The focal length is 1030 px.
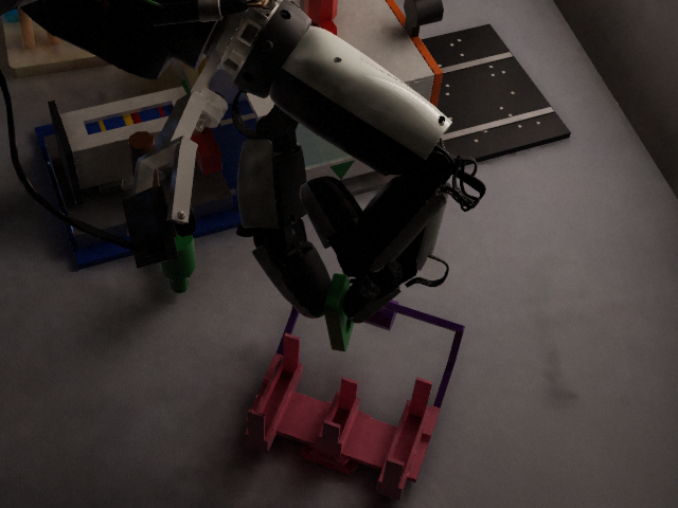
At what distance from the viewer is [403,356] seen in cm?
68.4

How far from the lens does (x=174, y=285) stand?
687mm

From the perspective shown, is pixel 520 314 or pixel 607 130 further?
pixel 607 130

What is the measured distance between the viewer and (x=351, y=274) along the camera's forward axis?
1.634 feet

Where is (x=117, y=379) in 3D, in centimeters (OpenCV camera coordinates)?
(-14.2, 8.0, 66.0)

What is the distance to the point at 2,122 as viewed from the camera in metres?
0.795

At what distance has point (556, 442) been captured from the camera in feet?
2.133

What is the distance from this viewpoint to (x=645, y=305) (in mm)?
722

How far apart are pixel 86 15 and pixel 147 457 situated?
0.273 metres

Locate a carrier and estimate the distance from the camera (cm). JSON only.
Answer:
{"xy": [343, 440], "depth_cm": 61.3}

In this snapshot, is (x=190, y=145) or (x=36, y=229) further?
(x=36, y=229)

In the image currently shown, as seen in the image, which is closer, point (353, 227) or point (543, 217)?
point (353, 227)

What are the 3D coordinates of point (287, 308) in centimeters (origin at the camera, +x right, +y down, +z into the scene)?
(-3.5, 3.7, 70.2)

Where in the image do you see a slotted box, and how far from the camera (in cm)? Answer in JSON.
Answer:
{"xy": [90, 160], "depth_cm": 69.8}

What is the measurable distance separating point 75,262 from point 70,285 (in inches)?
0.76

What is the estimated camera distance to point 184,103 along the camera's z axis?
488mm

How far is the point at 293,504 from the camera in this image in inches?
24.19

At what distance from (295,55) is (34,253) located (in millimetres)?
311

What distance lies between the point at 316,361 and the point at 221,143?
0.666 ft
